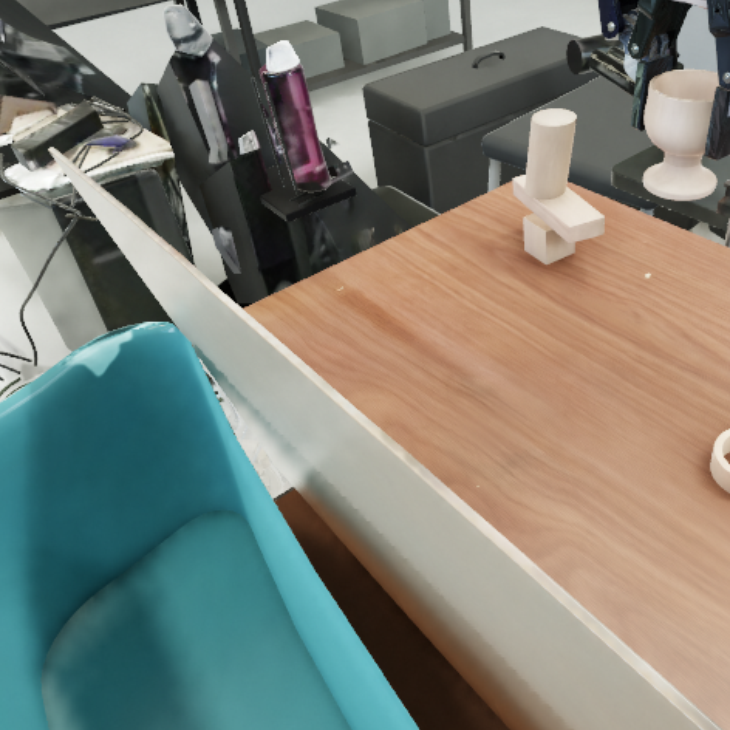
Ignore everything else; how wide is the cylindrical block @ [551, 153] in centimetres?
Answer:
3.0 centimeters
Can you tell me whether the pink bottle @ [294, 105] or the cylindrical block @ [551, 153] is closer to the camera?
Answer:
the cylindrical block
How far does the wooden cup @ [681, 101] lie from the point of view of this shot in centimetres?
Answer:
38.3 centimeters
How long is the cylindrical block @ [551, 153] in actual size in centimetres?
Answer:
6.3 centimeters
